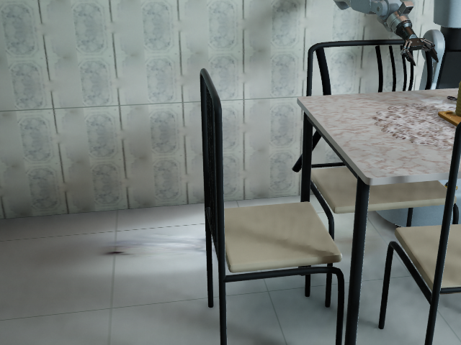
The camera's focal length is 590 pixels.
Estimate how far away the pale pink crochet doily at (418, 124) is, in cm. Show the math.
Physical size: about 26.3 cm
Endpoints: (374, 124), (452, 124)
Size in pixels = 452 - 374 = 78 px
Distance from the camera = focal length * physical size / size in pixels = 590 * 26.3 / 78 = 198.9 cm
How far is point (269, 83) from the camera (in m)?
2.96
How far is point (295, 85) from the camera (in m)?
2.99
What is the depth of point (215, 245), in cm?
189.0
